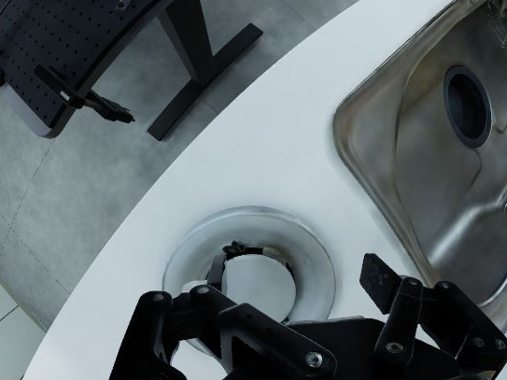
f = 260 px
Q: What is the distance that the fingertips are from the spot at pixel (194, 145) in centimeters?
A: 11.0 centimeters.
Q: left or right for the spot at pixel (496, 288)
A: Right.
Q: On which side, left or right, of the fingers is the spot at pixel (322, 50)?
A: Right.
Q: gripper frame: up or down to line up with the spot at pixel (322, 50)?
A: Up.
